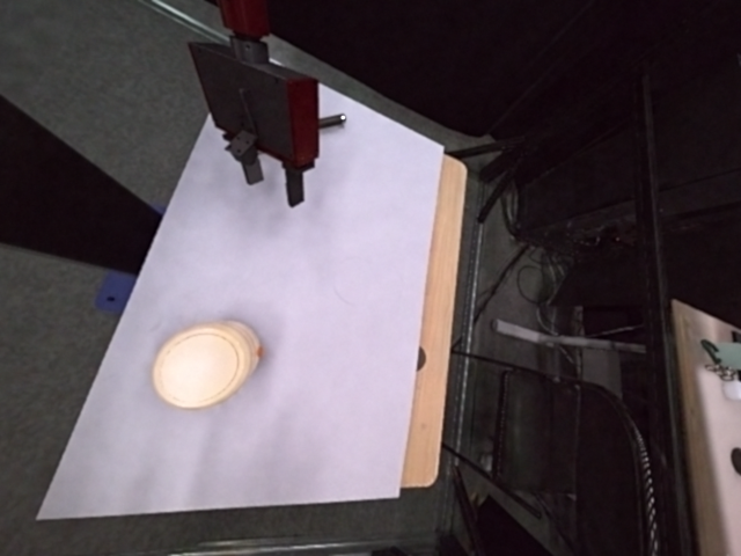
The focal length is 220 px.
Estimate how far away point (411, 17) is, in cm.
89.6
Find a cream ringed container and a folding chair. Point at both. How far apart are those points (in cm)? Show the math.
Cream ringed container: pixel (207, 353), depth ≈ 26.1 cm
Folding chair: pixel (584, 462), depth ≈ 57.4 cm
Offset in the image plane ≈ 86.4 cm
Depth offset = 57.4 − 26.1 = 31.3 cm
Total distance = √(offset in the image plane² + depth offset²) = √(86.4² + 31.3²) = 91.9 cm
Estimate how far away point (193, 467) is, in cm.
31.4
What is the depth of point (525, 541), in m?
0.898
